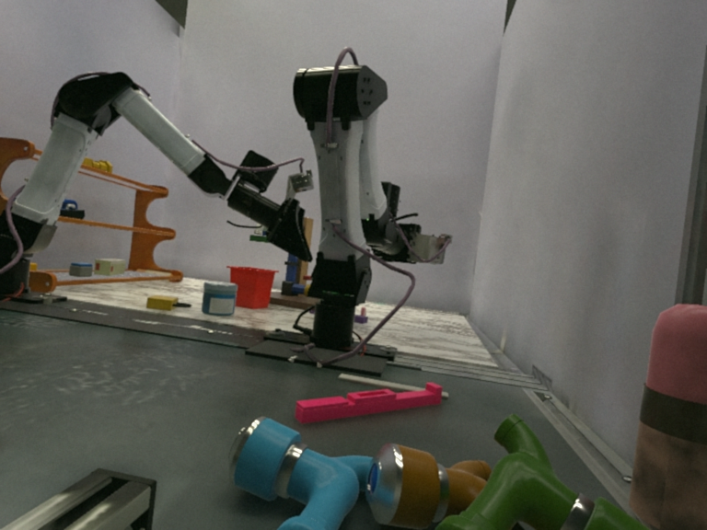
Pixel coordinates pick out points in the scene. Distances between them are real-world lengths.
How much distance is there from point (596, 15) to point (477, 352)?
0.528m

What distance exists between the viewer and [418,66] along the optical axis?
136.1 cm

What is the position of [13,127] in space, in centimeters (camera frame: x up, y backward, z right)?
(33.2, -95.1, -81.9)

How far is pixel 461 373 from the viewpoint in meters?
0.562

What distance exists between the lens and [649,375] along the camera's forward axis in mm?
244

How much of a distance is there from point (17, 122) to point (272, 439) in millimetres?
1158

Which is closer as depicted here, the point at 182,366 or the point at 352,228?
the point at 182,366

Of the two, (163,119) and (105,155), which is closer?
(163,119)

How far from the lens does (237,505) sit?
0.213 meters

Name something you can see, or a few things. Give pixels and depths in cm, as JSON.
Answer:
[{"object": "pink bar", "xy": [361, 406], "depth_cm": 35.6}, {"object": "red bin", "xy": [258, 288], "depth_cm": 91.0}, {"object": "orange shelf rack", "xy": [144, 265], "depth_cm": 129.5}, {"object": "light blue faucet", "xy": [271, 453], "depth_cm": 21.0}]

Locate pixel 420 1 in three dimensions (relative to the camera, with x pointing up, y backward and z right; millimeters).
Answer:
(910, -1361, 230)

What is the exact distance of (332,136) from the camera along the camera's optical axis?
520 mm

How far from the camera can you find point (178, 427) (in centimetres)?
29.4

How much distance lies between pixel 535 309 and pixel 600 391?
0.247 meters

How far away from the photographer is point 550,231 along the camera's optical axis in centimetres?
59.1

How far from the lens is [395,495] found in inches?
7.60

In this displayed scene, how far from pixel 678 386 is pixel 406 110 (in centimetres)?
129.1

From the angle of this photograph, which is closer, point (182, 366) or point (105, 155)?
point (182, 366)
